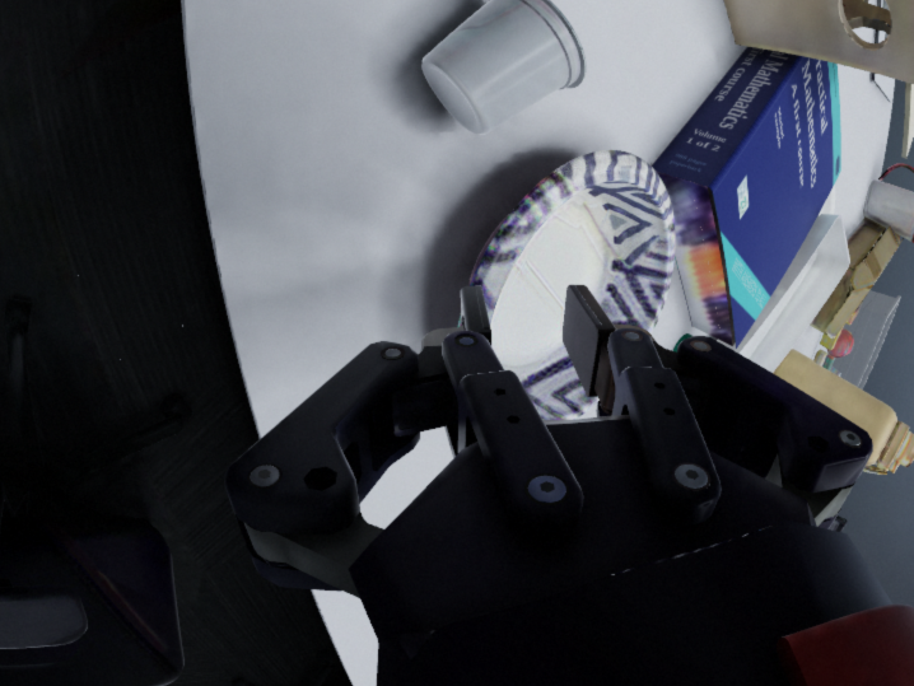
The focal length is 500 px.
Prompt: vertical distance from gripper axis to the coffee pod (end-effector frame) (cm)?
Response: 8.2 centimeters up

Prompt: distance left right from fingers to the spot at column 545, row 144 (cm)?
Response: 2.3 centimeters to the right

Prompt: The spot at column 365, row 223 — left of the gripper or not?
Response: Yes

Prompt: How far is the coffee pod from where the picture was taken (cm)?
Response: About 15.5 centimeters

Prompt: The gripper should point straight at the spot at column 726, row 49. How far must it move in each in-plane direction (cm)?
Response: 17.1 centimeters to the right; 12.1 centimeters up

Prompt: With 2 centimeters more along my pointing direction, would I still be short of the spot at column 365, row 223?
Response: Yes

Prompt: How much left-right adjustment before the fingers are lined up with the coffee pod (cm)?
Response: 0.5 centimeters to the right

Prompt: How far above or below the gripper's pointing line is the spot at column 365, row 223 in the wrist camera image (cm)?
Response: 1.9 centimeters up

